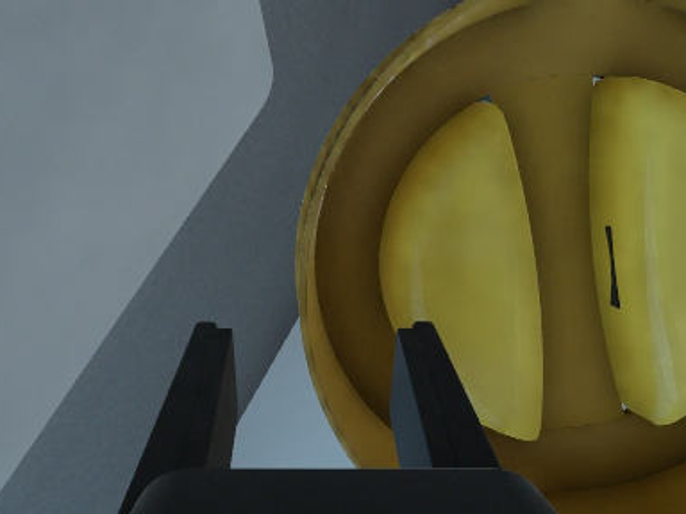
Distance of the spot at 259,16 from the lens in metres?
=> 0.686 m
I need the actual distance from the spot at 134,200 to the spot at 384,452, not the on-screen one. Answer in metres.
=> 0.530 m
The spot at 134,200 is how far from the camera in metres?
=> 0.609 m
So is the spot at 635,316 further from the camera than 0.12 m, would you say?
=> yep
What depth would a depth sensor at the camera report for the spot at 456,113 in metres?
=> 0.157 m
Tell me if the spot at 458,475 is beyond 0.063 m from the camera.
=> nope
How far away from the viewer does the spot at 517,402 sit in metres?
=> 0.151 m
